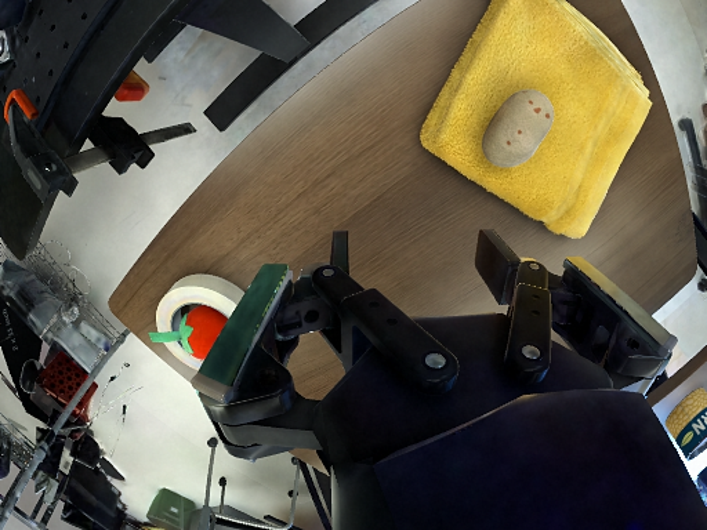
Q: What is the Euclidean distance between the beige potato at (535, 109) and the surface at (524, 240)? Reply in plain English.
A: 0.138 m or so.
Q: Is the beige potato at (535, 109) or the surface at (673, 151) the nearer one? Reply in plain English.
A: It looks like the beige potato at (535, 109) is nearer.
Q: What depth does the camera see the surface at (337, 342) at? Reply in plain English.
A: Depth: 0.122 m.
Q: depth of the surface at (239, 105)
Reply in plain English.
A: The camera is 0.805 m from the surface at (239, 105).
